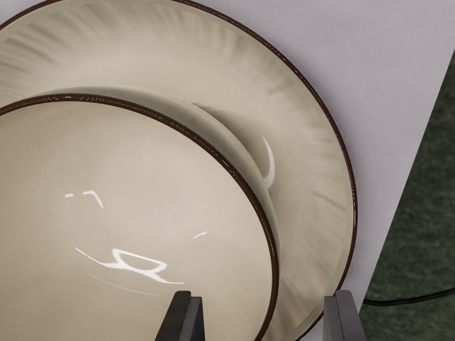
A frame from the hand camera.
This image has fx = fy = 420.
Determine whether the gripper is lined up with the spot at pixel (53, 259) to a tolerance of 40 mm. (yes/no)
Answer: no
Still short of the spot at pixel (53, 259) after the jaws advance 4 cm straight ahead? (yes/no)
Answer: yes
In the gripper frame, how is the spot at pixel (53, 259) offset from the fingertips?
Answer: left by 92 mm, down by 21 mm and forward by 58 mm
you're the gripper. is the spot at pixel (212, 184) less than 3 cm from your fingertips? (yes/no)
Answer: no
